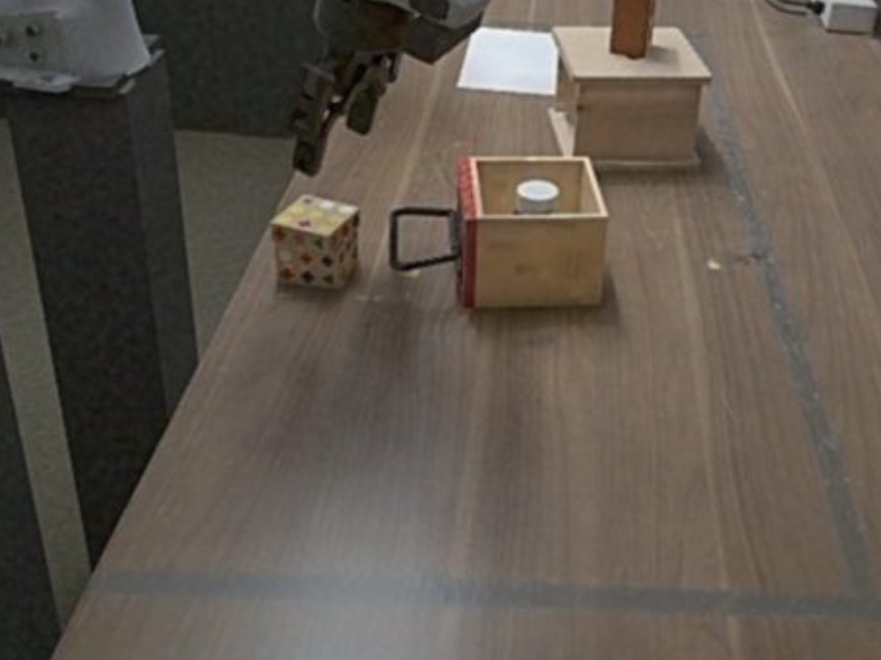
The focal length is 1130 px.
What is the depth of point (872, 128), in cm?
138.4
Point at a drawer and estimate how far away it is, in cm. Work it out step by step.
Location: (506, 258)
Edges: (389, 232), (606, 232)
Apparent size = 606 - 389 = 217 px
Actual size ≈ 19.4 cm
Depth = focal length · actual size / apparent size = 1130 · 19.4 / 217 = 101.0 cm
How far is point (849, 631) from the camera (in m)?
0.695
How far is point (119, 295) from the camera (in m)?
1.430
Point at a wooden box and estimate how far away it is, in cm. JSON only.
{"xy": [605, 90], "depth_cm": 118.2}
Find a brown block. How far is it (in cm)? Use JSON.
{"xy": [626, 12], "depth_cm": 119.9}
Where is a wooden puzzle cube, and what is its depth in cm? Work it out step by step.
Location: (320, 231)
Edges: (310, 286), (316, 197)
Apparent size = √((316 - 310)² + (286 - 197)²) = 89 px
Actual size ≈ 7.9 cm
Depth = focal length · actual size / apparent size = 1130 · 7.9 / 89 = 100.3 cm
